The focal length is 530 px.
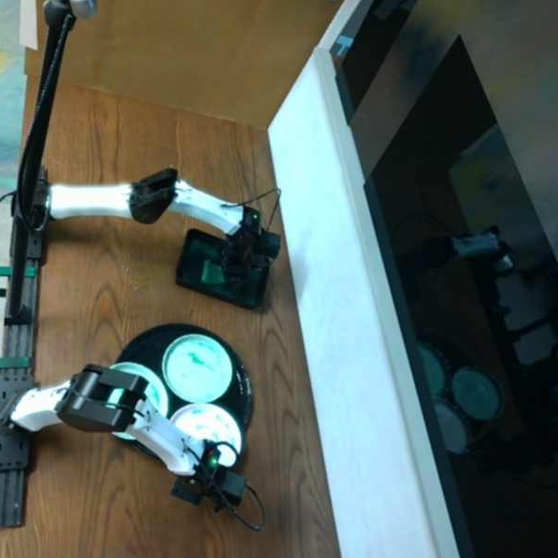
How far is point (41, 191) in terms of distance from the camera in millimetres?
1245

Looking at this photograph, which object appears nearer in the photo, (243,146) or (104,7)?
(104,7)

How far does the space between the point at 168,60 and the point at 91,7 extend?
1154 mm

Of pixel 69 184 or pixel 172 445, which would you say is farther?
pixel 69 184

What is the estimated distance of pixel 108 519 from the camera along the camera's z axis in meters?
1.14

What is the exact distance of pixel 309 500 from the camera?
1.36 metres

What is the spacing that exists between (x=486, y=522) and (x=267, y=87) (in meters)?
1.43

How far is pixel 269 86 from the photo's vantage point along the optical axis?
178.3 centimetres

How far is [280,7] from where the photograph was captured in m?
1.53

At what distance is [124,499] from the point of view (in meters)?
1.17

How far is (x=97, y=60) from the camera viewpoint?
1.60 m

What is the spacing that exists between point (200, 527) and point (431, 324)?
703 millimetres

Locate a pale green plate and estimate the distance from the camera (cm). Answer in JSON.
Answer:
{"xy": [194, 359], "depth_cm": 139.7}

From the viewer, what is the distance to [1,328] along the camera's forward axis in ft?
6.36

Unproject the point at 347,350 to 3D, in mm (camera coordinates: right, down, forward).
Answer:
(178, 185, 1376)

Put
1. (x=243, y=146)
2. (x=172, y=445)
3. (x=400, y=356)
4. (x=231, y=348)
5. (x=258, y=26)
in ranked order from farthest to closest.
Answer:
(x=243, y=146) → (x=258, y=26) → (x=231, y=348) → (x=400, y=356) → (x=172, y=445)

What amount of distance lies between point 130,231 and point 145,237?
45mm

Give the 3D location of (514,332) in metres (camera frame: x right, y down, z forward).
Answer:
(0.434, 0.098, 0.971)
